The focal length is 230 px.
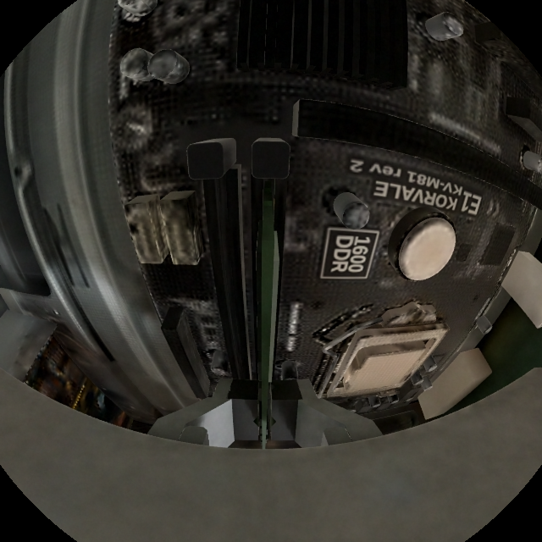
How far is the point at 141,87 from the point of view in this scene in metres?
0.034

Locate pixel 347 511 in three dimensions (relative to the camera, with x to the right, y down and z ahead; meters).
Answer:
(0.010, 0.030, 0.016)

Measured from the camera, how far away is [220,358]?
8.2cm

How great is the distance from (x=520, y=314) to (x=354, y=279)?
4.46 inches

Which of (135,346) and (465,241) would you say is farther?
(135,346)

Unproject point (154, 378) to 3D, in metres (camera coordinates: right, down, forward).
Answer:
(-0.081, 0.075, 0.134)

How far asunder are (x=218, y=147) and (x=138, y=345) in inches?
4.83

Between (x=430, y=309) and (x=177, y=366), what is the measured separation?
0.404ft

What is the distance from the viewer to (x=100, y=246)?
0.235 feet

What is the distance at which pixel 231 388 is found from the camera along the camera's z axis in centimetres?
6.9

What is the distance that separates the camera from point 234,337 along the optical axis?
2.99 inches

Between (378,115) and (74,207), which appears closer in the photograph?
(378,115)

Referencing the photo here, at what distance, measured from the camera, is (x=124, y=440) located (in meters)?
0.027

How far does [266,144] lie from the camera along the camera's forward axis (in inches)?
1.12

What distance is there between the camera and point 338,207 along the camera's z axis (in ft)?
0.156

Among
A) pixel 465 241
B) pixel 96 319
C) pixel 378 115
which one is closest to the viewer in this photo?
pixel 378 115

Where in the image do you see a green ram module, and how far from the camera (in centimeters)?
[270,250], 2.4 centimeters
